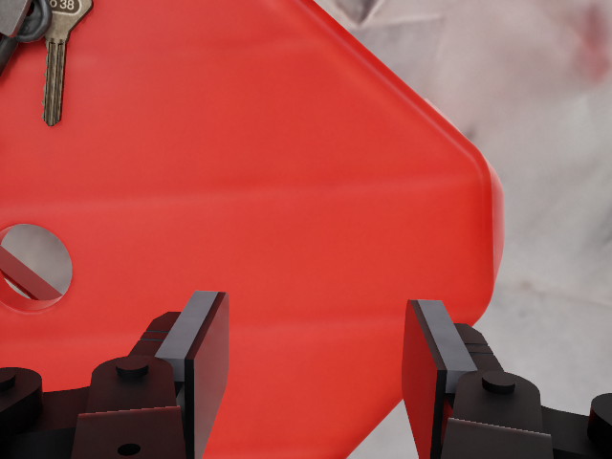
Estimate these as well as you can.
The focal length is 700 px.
1. Check whether pixel (459, 136) lies at a greater depth than pixel (483, 413).
1. Yes 2. No
1
2. Check whether pixel (277, 433) lies at a greater depth than pixel (488, 386).
1. No 2. Yes
2
3. Check whether pixel (116, 445) lies at a greater depth than pixel (383, 349).
1. No 2. Yes
1
4. depth from camera for pixel (350, 270)
1. 45.1 cm 2. 25.2 cm
2
